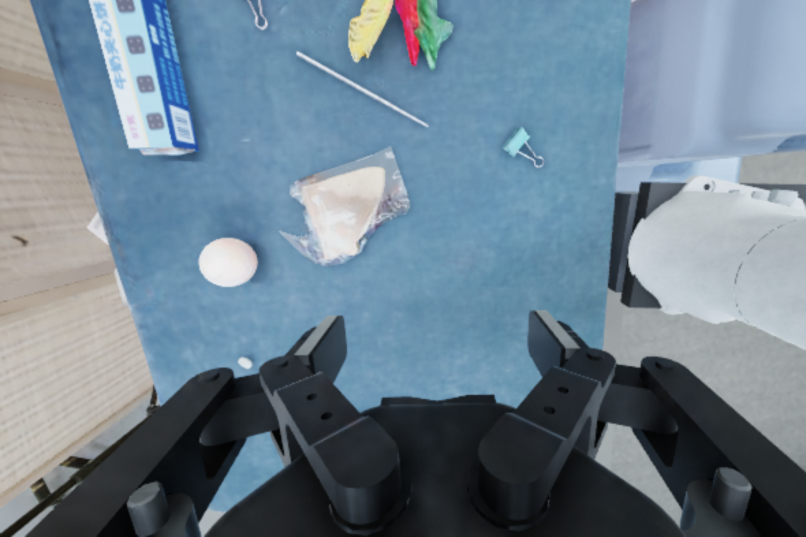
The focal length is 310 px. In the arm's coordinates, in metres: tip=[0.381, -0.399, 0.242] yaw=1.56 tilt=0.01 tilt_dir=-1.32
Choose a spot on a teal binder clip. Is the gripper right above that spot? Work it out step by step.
Teal binder clip: at (518, 142)
Where the gripper would land: (437, 233)
Offset right in the picture: about 0.106 m
Offset up in the picture: about 0.115 m
Picture right, in the arm's axes = (cos(yaw), sin(yaw)) = (cos(1.56), sin(1.56)) = (0.011, 1.000)
Picture up, in the arm's axes = (-sin(yaw), cos(yaw)) = (-1.000, 0.011)
Move = offset right * picture right + offset up * picture up = 0.106 * (0.011, 1.000) + 0.115 * (-1.000, 0.011) = (-0.114, 0.107) m
Target = tip + move = (0.381, -0.399) + (-0.114, 0.107) = (0.267, -0.292) m
Length of the move = sqrt((-0.114)^2 + 0.107^2) = 0.156 m
Lined up (within 0.02 m)? 0.156 >= 0.02, so no
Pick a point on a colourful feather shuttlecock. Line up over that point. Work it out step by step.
Colourful feather shuttlecock: at (417, 34)
Where the gripper would land: (437, 233)
Offset right in the picture: about -0.018 m
Offset up in the picture: about 0.238 m
Picture right, in the arm's axes = (cos(yaw), sin(yaw)) = (cos(1.56), sin(1.56)) = (0.011, 1.000)
Picture up, in the arm's axes = (-sin(yaw), cos(yaw)) = (-1.000, 0.011)
Move = offset right * picture right + offset up * picture up = -0.018 * (0.011, 1.000) + 0.238 * (-1.000, 0.011) = (-0.238, -0.015) m
Target = tip + move = (0.381, -0.399) + (-0.238, -0.015) = (0.143, -0.414) m
Length of the move = sqrt((-0.238)^2 + (-0.015)^2) = 0.238 m
Lined up already (within 0.02 m)? 0.238 >= 0.02, so no
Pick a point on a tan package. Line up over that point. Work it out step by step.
Tan package: at (357, 185)
Where the gripper would land: (437, 233)
Offset right in the picture: about -0.100 m
Offset up in the picture: about 0.068 m
Picture right, in the arm's axes = (cos(yaw), sin(yaw)) = (cos(1.56), sin(1.56)) = (0.011, 1.000)
Picture up, in the arm's axes = (-sin(yaw), cos(yaw)) = (-1.000, 0.011)
Move = offset right * picture right + offset up * picture up = -0.100 * (0.011, 1.000) + 0.068 * (-1.000, 0.011) = (-0.069, -0.099) m
Target = tip + move = (0.381, -0.399) + (-0.069, -0.099) = (0.312, -0.498) m
Length of the move = sqrt((-0.069)^2 + (-0.099)^2) = 0.121 m
Lined up already (within 0.02 m)? 0.121 >= 0.02, so no
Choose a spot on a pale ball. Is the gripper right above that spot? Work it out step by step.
Pale ball: at (235, 265)
Where the gripper would land: (437, 233)
Offset right in the picture: about -0.251 m
Offset up in the picture: about -0.026 m
Picture right, in the arm's axes = (cos(yaw), sin(yaw)) = (cos(1.56), sin(1.56)) = (0.011, 1.000)
Picture up, in the arm's axes = (-sin(yaw), cos(yaw)) = (-1.000, 0.011)
Move = offset right * picture right + offset up * picture up = -0.251 * (0.011, 1.000) + (-0.026) * (-1.000, 0.011) = (0.023, -0.251) m
Target = tip + move = (0.381, -0.399) + (0.023, -0.251) = (0.404, -0.650) m
Length of the move = sqrt(0.023^2 + (-0.251)^2) = 0.252 m
Lined up (within 0.02 m)? 0.252 >= 0.02, so no
